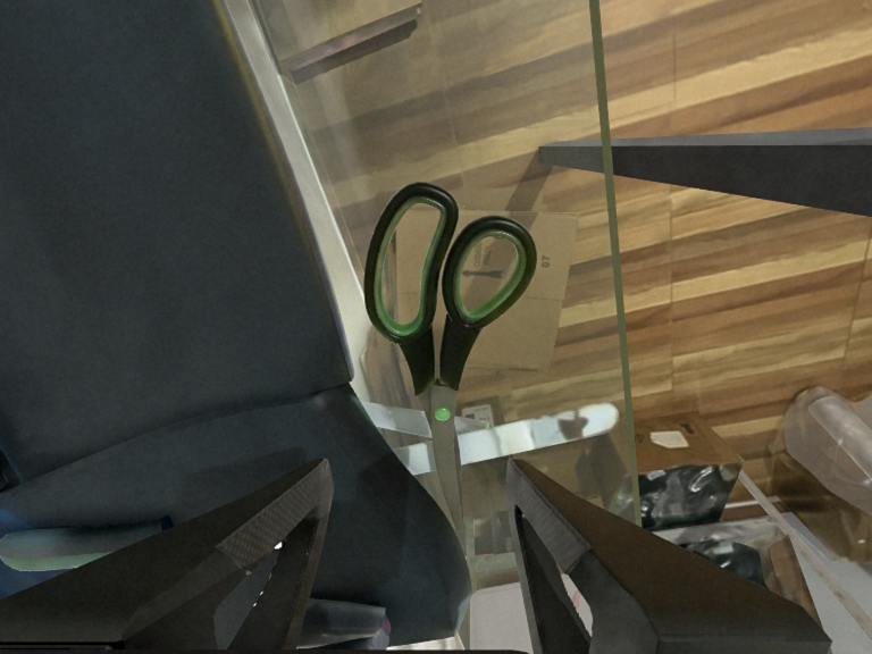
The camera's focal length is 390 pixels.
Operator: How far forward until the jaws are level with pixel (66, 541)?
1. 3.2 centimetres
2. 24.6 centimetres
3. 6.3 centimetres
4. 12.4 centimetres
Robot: 3
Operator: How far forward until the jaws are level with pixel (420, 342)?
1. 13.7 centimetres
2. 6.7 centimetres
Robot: 2
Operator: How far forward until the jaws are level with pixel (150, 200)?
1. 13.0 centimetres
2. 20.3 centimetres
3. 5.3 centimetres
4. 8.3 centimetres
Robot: 3
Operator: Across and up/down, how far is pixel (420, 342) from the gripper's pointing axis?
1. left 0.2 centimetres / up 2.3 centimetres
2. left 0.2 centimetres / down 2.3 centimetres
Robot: 1
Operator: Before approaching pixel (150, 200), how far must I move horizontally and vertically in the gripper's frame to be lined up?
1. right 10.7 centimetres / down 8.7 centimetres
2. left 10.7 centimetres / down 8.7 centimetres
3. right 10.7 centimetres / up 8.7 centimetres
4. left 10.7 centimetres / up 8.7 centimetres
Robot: 4
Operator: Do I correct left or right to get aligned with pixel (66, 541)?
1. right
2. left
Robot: 2
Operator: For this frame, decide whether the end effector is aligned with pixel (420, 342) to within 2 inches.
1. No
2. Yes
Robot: 2
